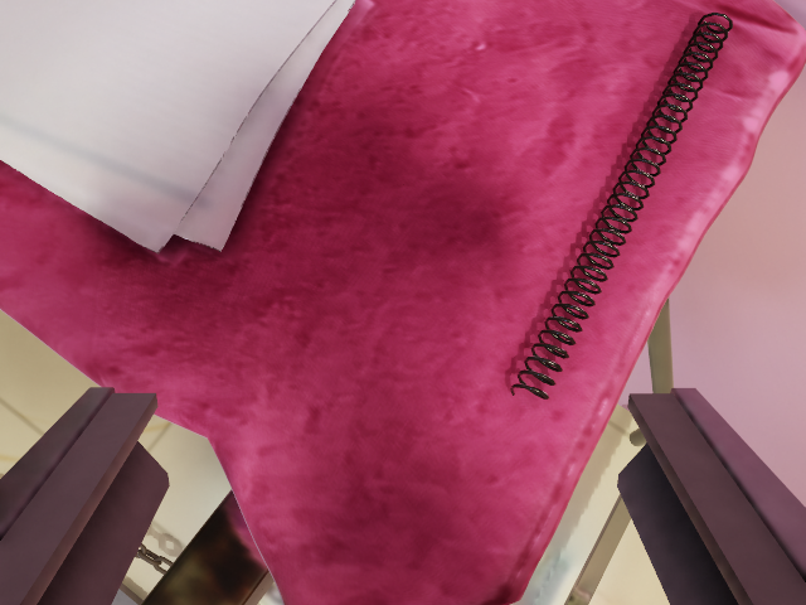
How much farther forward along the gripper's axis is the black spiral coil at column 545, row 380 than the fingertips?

11.0 cm

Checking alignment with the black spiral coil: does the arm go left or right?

right

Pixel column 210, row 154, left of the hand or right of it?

left

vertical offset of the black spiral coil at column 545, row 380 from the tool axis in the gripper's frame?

down by 5.5 cm

